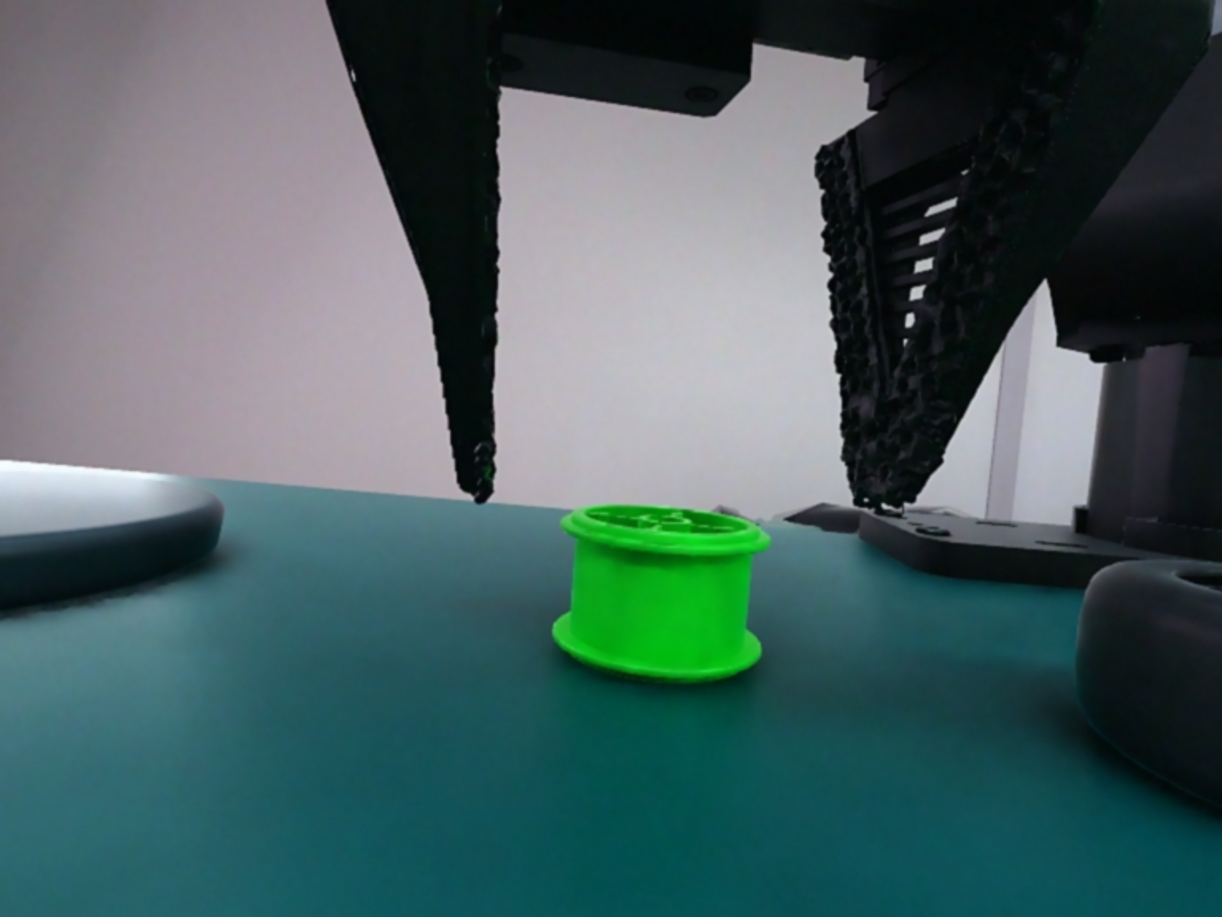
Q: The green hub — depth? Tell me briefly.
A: About 9.9 centimetres.
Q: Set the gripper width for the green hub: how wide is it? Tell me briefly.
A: 2.7 centimetres, roughly.
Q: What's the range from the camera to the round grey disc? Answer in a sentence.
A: It's 11.3 centimetres away.
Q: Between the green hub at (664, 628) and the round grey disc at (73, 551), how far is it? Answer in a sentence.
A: I'd say 9.8 centimetres.
